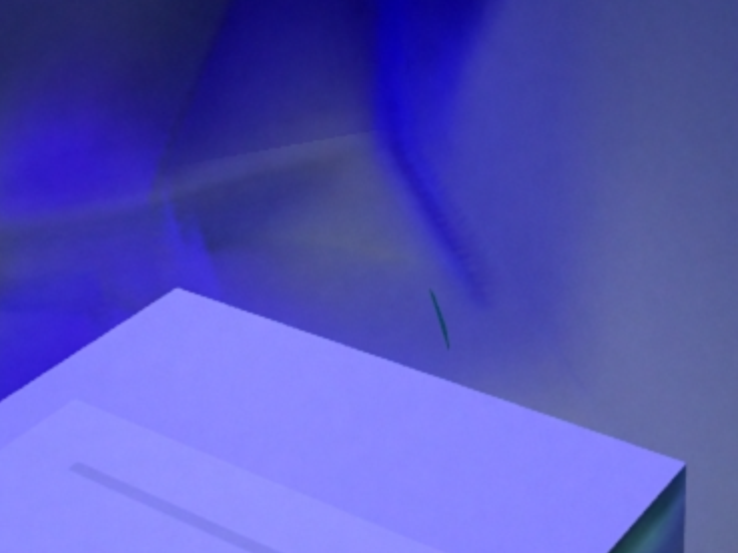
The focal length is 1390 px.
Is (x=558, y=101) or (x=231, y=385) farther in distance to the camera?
(x=558, y=101)

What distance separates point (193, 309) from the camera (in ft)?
0.65

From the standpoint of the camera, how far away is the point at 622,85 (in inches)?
12.21

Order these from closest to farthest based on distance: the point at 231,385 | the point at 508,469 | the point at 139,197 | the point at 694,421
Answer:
the point at 508,469 → the point at 231,385 → the point at 694,421 → the point at 139,197

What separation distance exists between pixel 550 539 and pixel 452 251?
0.27 m

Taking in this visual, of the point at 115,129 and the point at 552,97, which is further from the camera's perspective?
the point at 115,129

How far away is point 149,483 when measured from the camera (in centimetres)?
16.6

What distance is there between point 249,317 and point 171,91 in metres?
0.28

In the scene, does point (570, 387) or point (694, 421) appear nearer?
point (694, 421)

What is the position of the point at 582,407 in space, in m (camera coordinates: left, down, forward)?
(-0.052, 0.032, 0.339)

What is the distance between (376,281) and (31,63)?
13.7 centimetres

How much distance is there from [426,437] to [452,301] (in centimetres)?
22.6

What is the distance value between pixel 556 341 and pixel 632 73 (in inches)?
3.31

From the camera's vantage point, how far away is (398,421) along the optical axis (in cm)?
17.1

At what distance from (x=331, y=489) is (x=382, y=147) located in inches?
12.92

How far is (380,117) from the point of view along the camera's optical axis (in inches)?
19.06

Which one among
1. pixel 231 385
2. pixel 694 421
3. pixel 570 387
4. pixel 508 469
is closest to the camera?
pixel 508 469

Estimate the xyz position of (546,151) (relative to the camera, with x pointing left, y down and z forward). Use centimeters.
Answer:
(-4.6, -3.3, 36.2)

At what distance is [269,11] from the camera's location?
465 mm

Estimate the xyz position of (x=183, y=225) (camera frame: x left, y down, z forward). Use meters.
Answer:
(0.058, -0.016, 0.448)

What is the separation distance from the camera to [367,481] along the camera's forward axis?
6.35 inches

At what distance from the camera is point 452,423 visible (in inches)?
6.66

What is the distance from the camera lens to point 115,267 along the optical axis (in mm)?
429
